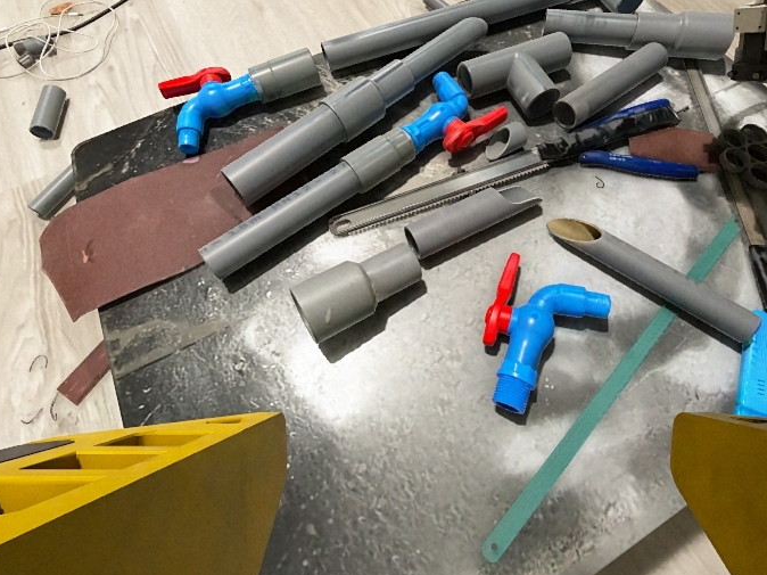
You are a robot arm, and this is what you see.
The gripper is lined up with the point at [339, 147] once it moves 0.071m left and 0.084m up.
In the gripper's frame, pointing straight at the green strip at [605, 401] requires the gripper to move down.
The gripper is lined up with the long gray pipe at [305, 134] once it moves 0.092m left and 0.090m up.
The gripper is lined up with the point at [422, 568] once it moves 0.004m left and 0.163m down.
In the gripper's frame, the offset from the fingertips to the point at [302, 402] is 0.082m left, 0.091m down and 0.185m forward.
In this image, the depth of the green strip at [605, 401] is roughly 0.277m.
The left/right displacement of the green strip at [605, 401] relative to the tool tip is 0.117m right.
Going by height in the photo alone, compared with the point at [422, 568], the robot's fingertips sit higher.
